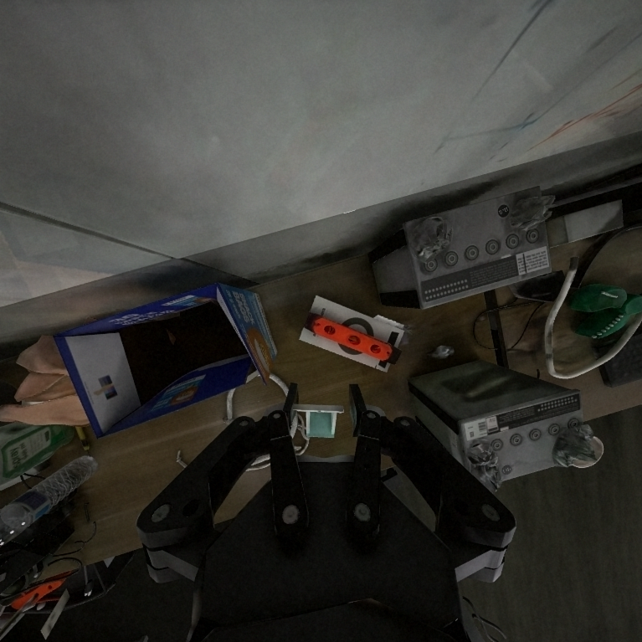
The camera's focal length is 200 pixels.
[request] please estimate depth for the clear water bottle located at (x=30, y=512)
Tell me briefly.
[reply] Somewhere near 15.7 in.
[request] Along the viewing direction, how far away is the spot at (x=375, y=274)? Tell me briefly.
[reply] 19.8 in from the camera.
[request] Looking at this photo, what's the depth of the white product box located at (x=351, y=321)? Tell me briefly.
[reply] Close to 18.4 in.
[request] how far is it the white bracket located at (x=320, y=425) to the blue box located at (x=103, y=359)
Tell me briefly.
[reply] The distance is about 13.9 in.
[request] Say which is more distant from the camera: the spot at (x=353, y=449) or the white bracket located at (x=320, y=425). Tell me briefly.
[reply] The spot at (x=353, y=449) is further.
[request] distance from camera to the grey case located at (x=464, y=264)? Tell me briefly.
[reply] 12.5 in, roughly.
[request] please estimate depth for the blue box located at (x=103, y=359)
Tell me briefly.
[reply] Maybe 12.2 in.
